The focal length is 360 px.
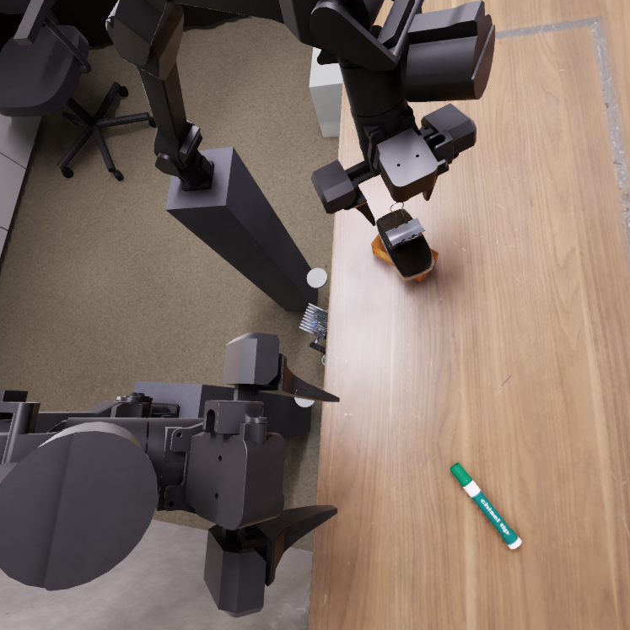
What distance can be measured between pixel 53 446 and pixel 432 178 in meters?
0.360

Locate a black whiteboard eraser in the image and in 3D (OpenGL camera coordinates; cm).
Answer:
[410, 266], at (14.5, 7.5, -53.7)

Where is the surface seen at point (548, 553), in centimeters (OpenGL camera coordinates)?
(31.0, -31.6, -47.1)

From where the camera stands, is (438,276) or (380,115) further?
(438,276)

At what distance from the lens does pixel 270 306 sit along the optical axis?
1.600 metres

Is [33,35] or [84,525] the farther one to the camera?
[33,35]

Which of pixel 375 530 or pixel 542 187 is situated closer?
pixel 375 530

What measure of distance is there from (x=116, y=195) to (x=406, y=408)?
2049 mm

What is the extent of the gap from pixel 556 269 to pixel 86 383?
192.4 centimetres

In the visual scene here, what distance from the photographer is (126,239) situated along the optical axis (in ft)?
6.161

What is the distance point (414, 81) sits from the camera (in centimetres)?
30.0

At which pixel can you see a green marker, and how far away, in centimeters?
(510,538), 46.9 centimeters

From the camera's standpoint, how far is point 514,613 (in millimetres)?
464

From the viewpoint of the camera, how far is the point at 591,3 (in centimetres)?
65.0

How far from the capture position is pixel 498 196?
60.2 centimetres

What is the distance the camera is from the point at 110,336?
1.753 metres

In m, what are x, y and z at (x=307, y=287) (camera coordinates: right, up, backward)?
(-0.029, 0.109, -1.379)

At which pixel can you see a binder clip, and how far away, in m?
(407, 230), 0.520 m

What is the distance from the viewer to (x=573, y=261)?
1.805 feet

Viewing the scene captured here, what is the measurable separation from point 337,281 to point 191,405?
0.342 m
